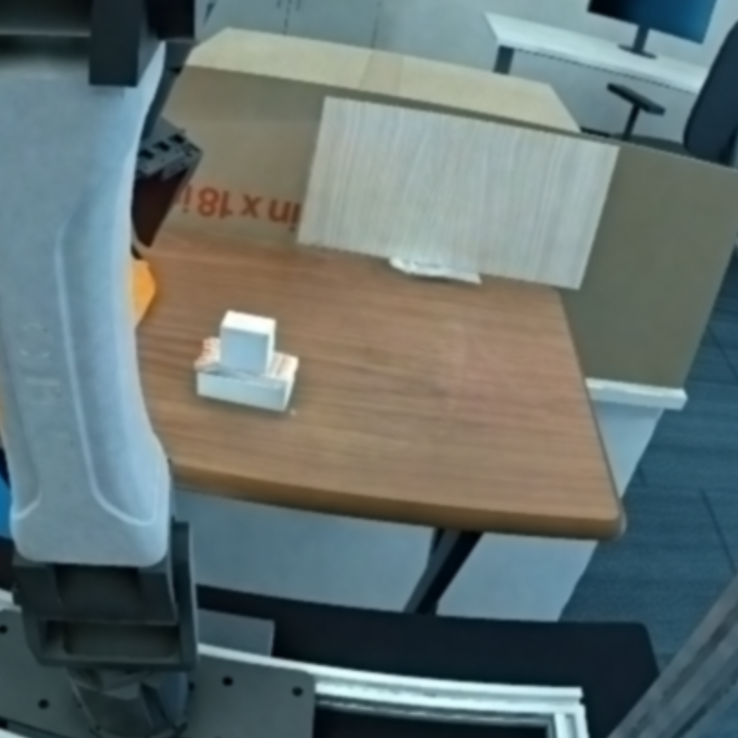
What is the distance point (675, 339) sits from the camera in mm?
775

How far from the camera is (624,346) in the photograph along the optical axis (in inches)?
30.82

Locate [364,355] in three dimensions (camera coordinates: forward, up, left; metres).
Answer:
(0.595, 0.011, 0.004)

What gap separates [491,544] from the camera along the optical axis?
1.011m

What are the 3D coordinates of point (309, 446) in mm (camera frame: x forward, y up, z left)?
(499, -55, 42)

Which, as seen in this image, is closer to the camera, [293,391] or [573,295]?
[293,391]

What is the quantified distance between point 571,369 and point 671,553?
1.072 m

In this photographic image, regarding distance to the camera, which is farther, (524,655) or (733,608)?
(524,655)

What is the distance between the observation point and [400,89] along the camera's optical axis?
799 mm

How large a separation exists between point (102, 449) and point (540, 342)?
490 mm

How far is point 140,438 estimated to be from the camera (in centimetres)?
26.7

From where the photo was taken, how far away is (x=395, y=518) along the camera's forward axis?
46.9 centimetres

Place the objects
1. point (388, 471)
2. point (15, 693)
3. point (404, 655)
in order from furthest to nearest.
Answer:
point (388, 471), point (404, 655), point (15, 693)

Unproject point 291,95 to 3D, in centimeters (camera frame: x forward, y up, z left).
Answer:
(65.9, 26.5, 8.2)

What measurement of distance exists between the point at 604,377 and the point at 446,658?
473 mm

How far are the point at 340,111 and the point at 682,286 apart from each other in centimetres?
42.4

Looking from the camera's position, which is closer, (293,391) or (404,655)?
(404,655)

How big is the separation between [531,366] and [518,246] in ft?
0.554

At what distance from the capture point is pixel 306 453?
49.3 centimetres

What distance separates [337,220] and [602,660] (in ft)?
1.610

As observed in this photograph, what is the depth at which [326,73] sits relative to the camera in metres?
0.810

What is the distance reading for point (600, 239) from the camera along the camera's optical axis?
2.353ft

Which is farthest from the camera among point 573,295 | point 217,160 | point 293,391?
point 573,295
